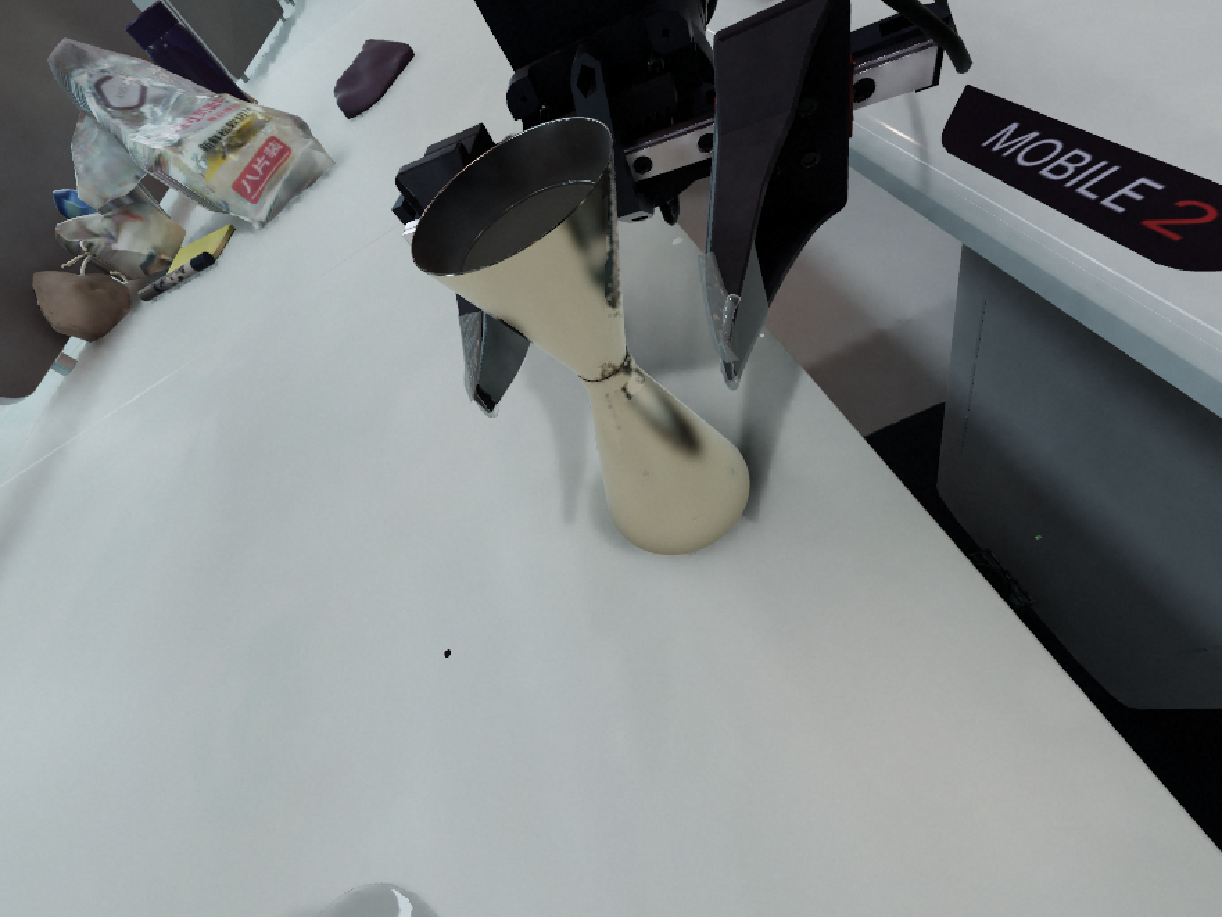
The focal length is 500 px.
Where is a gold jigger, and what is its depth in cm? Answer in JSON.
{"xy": [502, 254], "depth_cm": 10.7}
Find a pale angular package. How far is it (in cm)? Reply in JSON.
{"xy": [104, 192], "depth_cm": 60.6}
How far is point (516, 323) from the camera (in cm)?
10.2
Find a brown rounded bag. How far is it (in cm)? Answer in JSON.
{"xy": [107, 300], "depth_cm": 66.4}
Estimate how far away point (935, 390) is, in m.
0.90
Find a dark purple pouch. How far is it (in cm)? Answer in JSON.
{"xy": [386, 57], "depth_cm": 73.5}
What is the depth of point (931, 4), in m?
0.13
